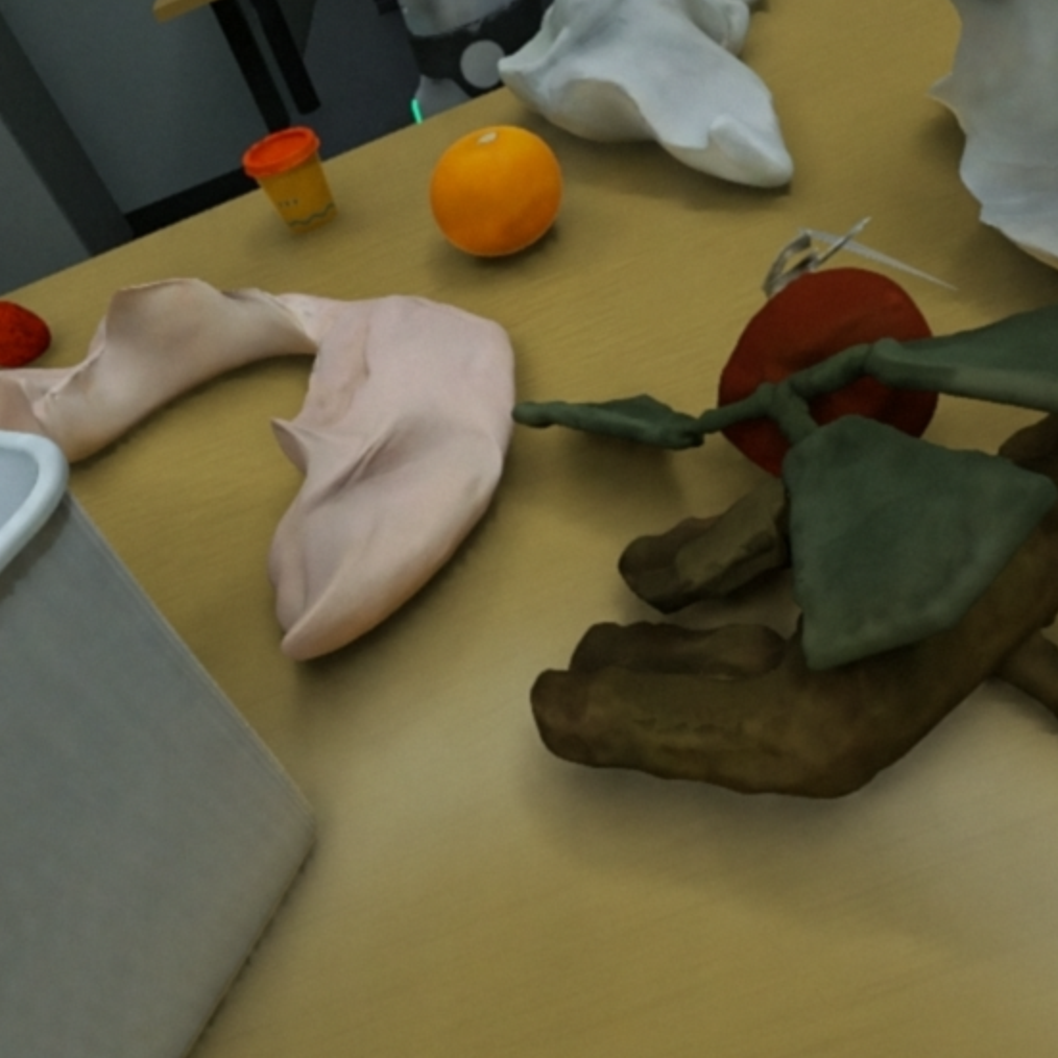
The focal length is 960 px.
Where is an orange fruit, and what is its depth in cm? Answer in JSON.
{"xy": [500, 206], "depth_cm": 50.2}
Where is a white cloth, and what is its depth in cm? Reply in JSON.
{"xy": [592, 72], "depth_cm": 53.8}
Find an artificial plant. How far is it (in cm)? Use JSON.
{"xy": [853, 409], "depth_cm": 30.2}
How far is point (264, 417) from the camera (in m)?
0.504
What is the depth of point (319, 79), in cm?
134.3
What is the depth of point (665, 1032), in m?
0.239
